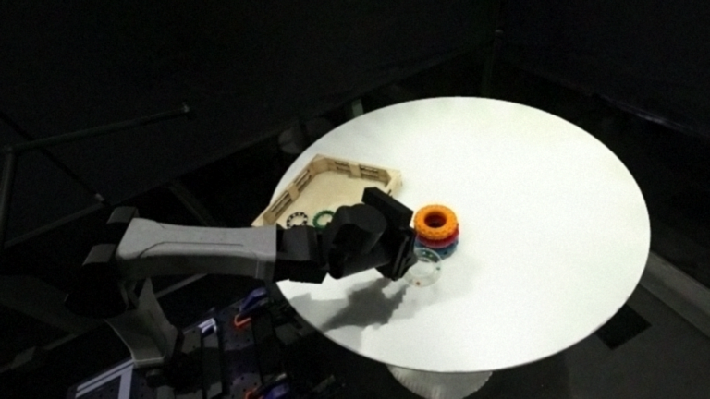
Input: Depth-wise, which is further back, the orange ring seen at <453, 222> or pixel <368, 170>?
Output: pixel <368, 170>
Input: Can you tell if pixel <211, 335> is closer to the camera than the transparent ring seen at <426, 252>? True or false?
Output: false
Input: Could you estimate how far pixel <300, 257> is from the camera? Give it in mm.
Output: roughly 412 mm
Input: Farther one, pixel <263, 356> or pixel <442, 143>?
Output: pixel <442, 143>
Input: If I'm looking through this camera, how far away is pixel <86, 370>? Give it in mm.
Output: roughly 762 mm
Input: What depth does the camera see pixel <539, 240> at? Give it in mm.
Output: roughly 626 mm
